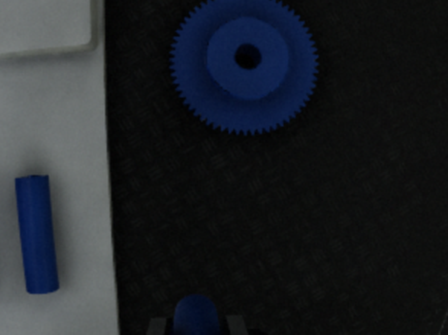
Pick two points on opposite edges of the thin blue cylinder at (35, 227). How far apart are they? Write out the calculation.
Actual size ≈ 5.0 cm
Opposite edges: (31, 175), (42, 293)
Size in the image = sqrt((42 - 31)^2 + (293 - 175)^2) = 119 px
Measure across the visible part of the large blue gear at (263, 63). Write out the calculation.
Actual size ≈ 6.2 cm
Opposite edges: (171, 63), (318, 63)
Size in the image = 318 - 171 = 147 px
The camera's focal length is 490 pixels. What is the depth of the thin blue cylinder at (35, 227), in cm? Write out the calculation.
Distance = focal length * actual size / size in the image = 490 * 5.0 / 119 = 20.6 cm
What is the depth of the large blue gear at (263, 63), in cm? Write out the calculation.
Distance = focal length * actual size / size in the image = 490 * 6.2 / 147 = 20.7 cm
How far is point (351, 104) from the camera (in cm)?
20.7
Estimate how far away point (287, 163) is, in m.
0.21
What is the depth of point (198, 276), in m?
0.22
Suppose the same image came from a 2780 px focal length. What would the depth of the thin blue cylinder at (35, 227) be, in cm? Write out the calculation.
Distance = focal length * actual size / size in the image = 2780 * 5.0 / 119 = 116.8 cm
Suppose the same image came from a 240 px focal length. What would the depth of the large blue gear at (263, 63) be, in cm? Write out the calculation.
Distance = focal length * actual size / size in the image = 240 * 6.2 / 147 = 10.1 cm
